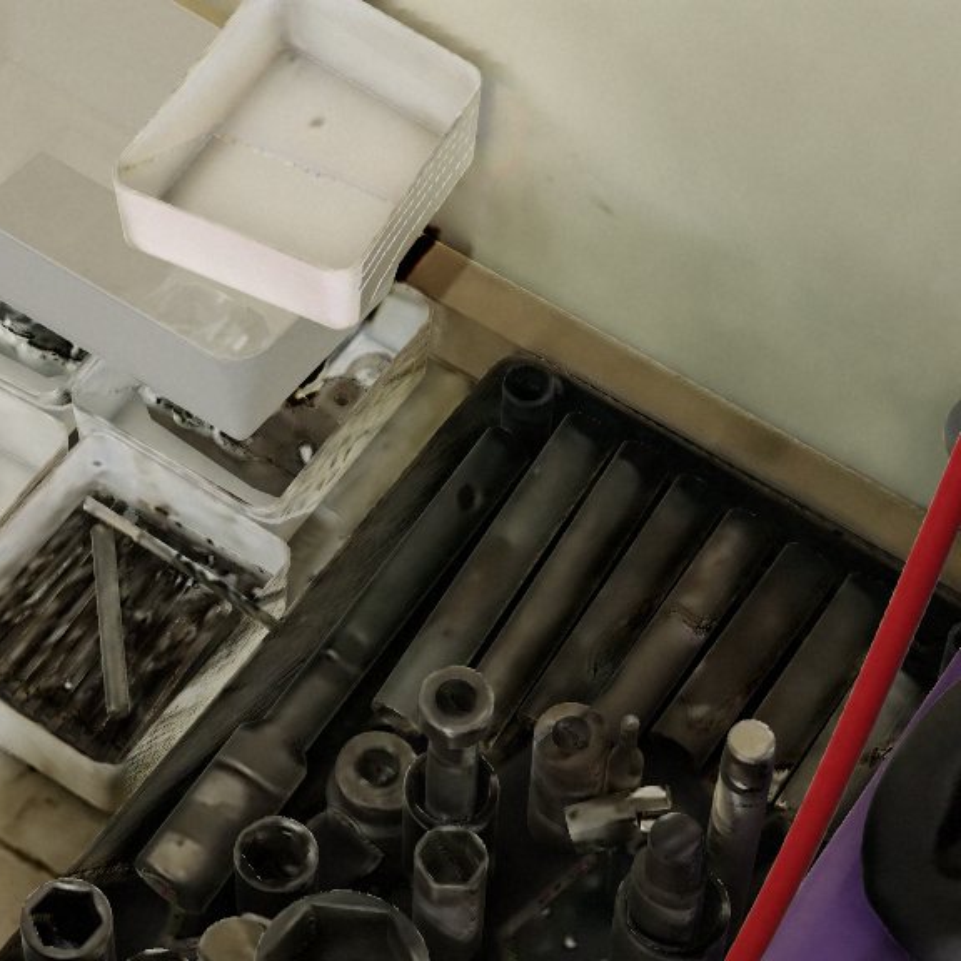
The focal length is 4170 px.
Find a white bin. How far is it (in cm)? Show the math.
Location: (334, 201)
Endpoints: (210, 278), (395, 20)
Span in pixels = sqrt((395 - 210)**2 + (278 - 20)**2) = 317 px
Physical span ~ 10.9 cm
Depth = focal length * physical span / span in pixels = 4170 * 10.9 / 317 = 143.4 cm
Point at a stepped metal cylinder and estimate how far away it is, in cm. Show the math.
Location: (673, 868)
Endpoints: (630, 875), (705, 886)
Span in pixels = sqrt((705 - 630)**2 + (886 - 875)**2) = 76 px
Physical span ~ 2.3 cm
Depth = focal length * physical span / span in pixels = 4170 * 2.3 / 76 = 126.2 cm
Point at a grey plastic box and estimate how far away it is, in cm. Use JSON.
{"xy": [206, 392], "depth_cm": 145.3}
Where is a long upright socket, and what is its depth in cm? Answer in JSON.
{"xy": [461, 721], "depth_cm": 132.1}
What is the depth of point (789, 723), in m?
1.424
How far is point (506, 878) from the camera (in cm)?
142.6
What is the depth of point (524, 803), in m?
1.441
